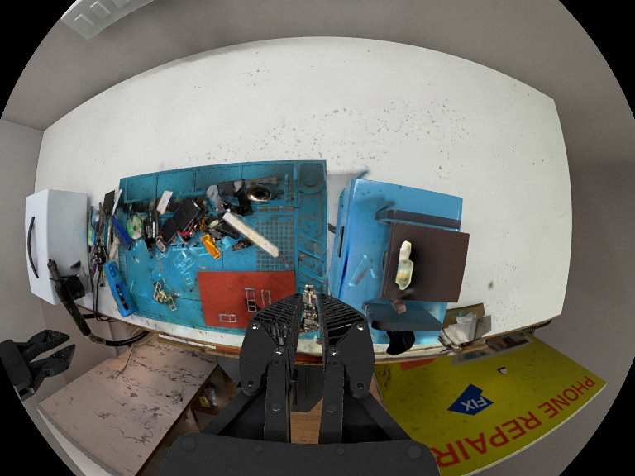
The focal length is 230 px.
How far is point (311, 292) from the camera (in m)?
0.17
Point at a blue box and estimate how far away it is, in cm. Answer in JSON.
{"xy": [365, 221], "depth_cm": 27.5}
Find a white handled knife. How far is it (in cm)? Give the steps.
Location: (231, 221)
Edge pixels: (224, 214), (287, 262)
Size in pixels = √((287 − 224)² + (262 − 214)²) = 79 px
Real size ≈ 12.9 cm
Depth = focal length × real size / size in pixels = 230 × 12.9 / 79 = 37.6 cm
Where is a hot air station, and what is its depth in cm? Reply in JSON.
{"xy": [61, 227], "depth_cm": 28.8}
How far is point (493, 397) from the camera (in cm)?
50.3
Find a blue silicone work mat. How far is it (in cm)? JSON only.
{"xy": [286, 220], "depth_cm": 36.8}
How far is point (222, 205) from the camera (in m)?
0.36
